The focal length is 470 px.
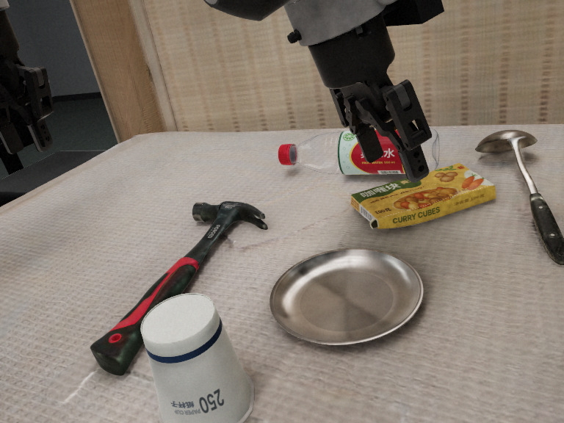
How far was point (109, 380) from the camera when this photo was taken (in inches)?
15.81

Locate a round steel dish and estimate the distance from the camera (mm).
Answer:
(366,286), 448 mm

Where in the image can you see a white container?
(198,335)

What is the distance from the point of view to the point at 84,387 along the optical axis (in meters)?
0.399

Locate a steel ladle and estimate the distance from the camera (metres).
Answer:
(546, 224), 0.462 metres

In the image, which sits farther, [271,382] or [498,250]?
[498,250]

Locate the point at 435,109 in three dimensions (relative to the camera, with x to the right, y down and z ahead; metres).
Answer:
(0.297, -0.196, 0.909)

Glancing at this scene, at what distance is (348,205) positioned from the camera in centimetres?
60.3

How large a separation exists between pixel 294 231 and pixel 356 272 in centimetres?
12.0

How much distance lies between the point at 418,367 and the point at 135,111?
1.116m

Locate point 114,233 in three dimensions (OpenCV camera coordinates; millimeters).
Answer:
(-233, 30, 658)

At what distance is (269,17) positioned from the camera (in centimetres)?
92.2

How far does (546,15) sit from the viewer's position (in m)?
0.775

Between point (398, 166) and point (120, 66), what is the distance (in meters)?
0.894

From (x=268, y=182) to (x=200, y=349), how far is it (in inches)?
16.94

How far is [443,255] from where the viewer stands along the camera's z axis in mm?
473

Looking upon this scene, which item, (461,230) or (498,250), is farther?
(461,230)

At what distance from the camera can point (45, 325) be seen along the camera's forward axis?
490 millimetres

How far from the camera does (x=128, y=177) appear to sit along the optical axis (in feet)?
2.817

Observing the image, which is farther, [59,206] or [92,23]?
[92,23]
